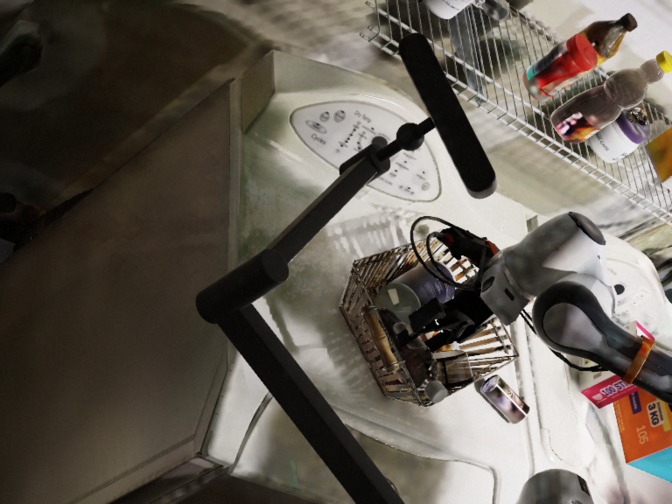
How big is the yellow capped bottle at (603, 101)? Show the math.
Actual span ~ 20.8 cm
Edges: (557, 132), (658, 65)
Span in the image = sqrt((658 - 557)**2 + (132 - 65)**2) = 121 px
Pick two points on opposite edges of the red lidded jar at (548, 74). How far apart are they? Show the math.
Actual span ~ 9.7 cm
Edges: (526, 90), (571, 58)
Span in the image = sqrt((571 - 526)**2 + (90 - 58)**2) = 55 px
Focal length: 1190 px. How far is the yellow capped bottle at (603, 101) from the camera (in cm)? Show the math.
Depth = focal length * actual span / span in the image = 1190 * 20.8 / 121 = 204.6 cm
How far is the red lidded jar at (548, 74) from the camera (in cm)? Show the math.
Depth = focal length * actual span / span in the image = 1190 * 9.7 / 55 = 209.9 cm
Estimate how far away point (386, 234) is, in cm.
214.7
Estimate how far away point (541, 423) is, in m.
2.214
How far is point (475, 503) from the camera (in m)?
2.050
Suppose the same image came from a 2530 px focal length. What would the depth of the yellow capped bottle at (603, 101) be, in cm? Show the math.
Depth = focal length * actual span / span in the image = 2530 * 20.8 / 121 = 434.9 cm
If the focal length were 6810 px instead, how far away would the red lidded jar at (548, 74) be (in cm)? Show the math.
Depth = focal length * actual span / span in the image = 6810 * 9.7 / 55 = 1201.0 cm
